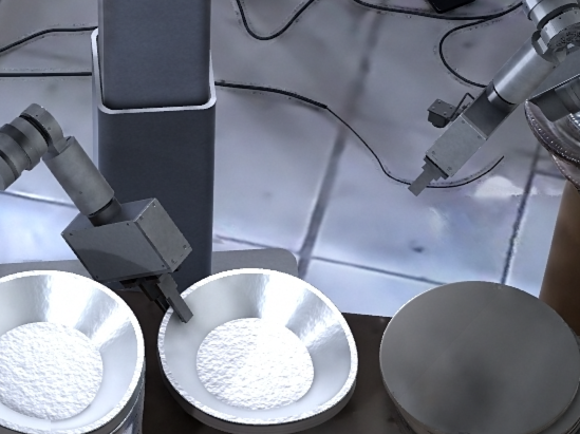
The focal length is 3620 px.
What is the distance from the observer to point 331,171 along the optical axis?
5791 mm

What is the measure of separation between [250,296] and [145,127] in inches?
18.03

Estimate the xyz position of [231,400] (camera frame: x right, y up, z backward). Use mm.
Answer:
(-71, -226, -4452)

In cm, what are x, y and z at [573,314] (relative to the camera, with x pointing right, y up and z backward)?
(40.9, -14.0, -521.6)

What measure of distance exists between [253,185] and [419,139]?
0.946ft

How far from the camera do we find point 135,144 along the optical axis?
4.93m

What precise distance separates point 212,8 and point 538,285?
0.77 meters

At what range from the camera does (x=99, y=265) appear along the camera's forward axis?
4478mm

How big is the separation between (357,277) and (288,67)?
0.45 m

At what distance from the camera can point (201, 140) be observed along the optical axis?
493.6 centimetres

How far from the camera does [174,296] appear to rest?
447.1 cm

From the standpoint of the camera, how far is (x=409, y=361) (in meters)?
4.48

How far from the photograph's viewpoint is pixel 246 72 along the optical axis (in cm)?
592.1

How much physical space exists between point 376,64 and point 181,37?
119.1cm

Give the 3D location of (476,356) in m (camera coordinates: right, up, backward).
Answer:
(0.232, -0.173, -4.490)

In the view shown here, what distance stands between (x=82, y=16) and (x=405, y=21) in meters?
0.53

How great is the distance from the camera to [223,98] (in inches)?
231.60

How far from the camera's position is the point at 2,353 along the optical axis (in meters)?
4.30
